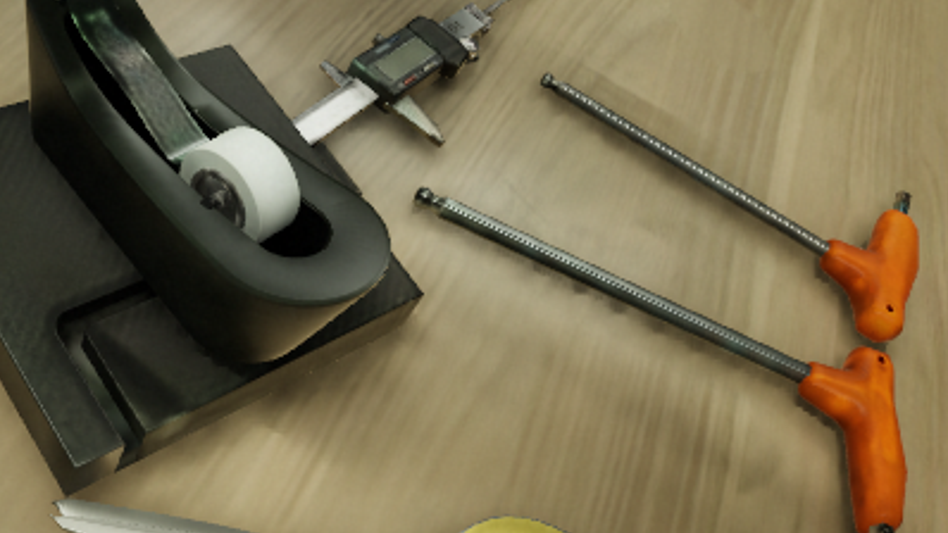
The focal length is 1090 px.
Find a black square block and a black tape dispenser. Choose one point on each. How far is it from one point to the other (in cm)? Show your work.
Black square block: pixel (15, 281), depth ≈ 37.9 cm
Black tape dispenser: pixel (246, 284), depth ≈ 34.1 cm
Gap across the image ≈ 8.5 cm
Depth gap = 37.9 - 34.1 = 3.8 cm
Straight-line distance = √(gap across the image² + depth gap²) = √(8.5² + 3.8²) = 9.3 cm
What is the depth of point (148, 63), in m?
0.40
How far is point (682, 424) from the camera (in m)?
0.47
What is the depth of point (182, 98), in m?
0.40
